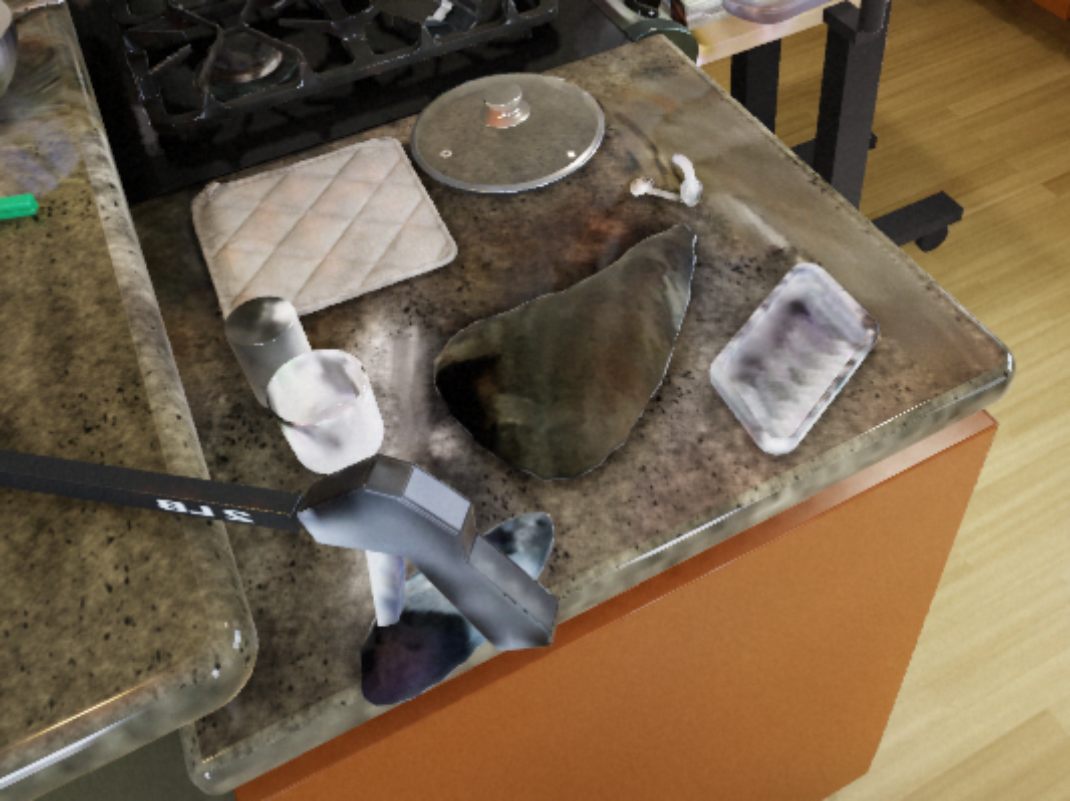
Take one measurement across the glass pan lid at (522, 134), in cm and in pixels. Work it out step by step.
Real size: about 19.2 cm
Opposite edges: (409, 134), (601, 134)
Size in the image = 601 - 409 = 192 px
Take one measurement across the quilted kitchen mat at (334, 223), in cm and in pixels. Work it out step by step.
Real size: about 20.6 cm
Opposite edges: (207, 265), (427, 194)
Size in the image = sqrt((427 - 207)^2 + (265 - 194)^2) = 231 px
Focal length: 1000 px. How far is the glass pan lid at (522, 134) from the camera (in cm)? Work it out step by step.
Depth = focal length * real size / size in the image = 1000 * 19.2 / 192 = 100.0 cm
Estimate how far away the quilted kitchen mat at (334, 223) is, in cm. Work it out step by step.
Depth = focal length * real size / size in the image = 1000 * 20.6 / 231 = 89.2 cm
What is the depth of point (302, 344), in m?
0.752
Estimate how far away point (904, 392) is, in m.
0.753
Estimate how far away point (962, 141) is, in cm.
241.5
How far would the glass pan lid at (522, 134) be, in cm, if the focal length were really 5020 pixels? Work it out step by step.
Depth = focal length * real size / size in the image = 5020 * 19.2 / 192 = 502.0 cm
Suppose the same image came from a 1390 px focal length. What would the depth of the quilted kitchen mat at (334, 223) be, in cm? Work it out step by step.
Depth = focal length * real size / size in the image = 1390 * 20.6 / 231 = 124.0 cm
